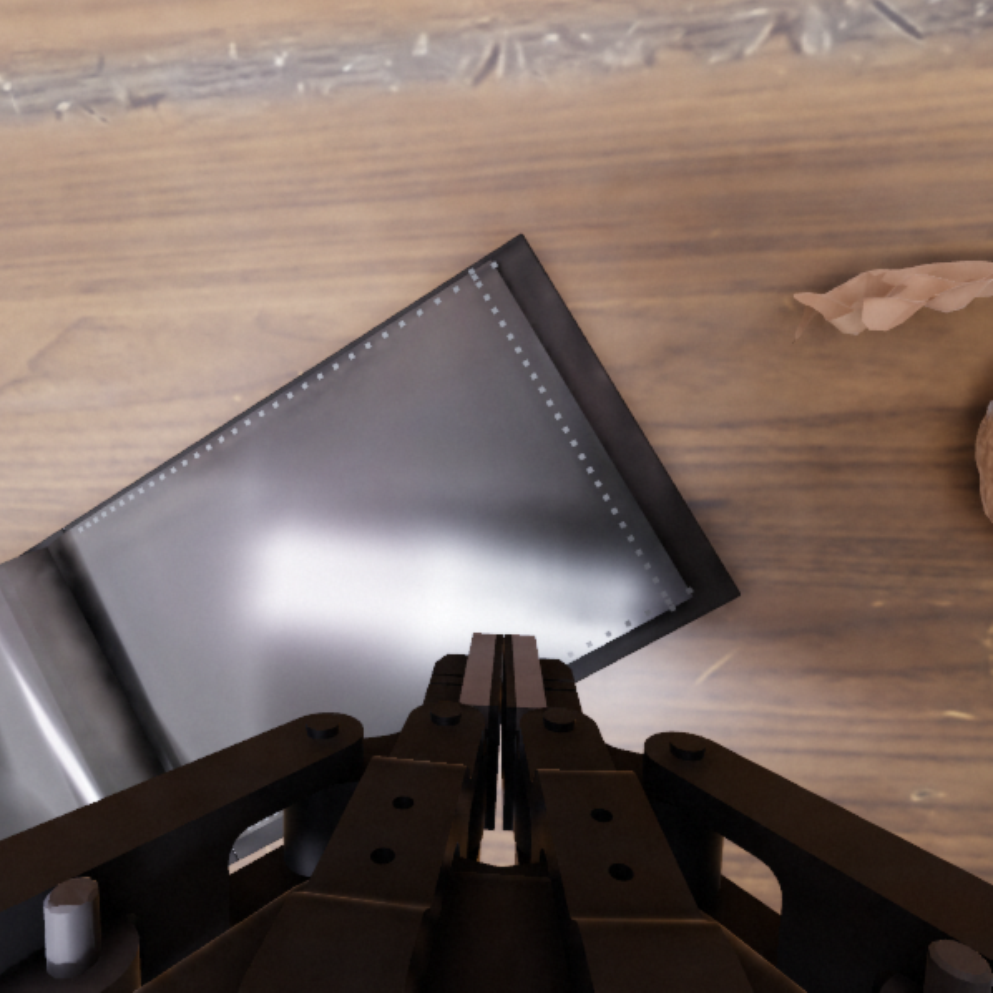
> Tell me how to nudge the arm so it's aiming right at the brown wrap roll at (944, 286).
Right by 9.5 cm, then up by 8.5 cm.
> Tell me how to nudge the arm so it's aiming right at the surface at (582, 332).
Right by 2.2 cm, then up by 7.8 cm.
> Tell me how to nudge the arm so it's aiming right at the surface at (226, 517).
Left by 8.7 cm, then up by 2.2 cm.
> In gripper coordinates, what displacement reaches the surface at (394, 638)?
Left by 3.3 cm, then down by 1.3 cm, then forward by 6.1 cm.
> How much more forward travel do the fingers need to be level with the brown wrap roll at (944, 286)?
2.1 cm.
